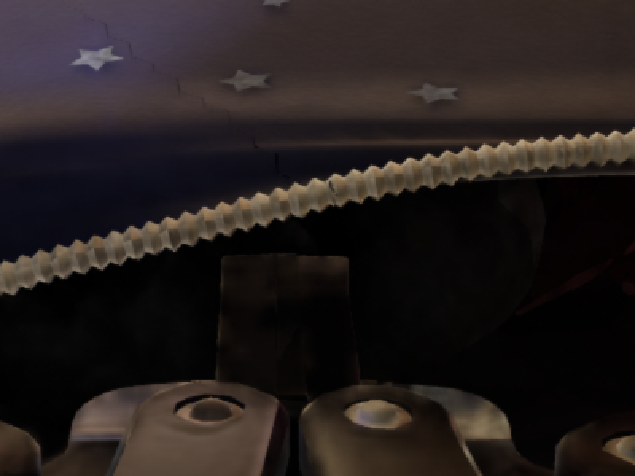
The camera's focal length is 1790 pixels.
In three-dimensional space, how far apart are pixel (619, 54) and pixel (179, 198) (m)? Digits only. 0.051
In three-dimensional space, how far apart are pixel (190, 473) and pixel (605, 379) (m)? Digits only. 0.132
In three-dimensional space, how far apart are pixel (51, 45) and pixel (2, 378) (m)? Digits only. 0.037
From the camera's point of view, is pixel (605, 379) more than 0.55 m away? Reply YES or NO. NO
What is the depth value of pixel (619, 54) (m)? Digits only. 0.180
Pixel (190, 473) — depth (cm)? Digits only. 12.2
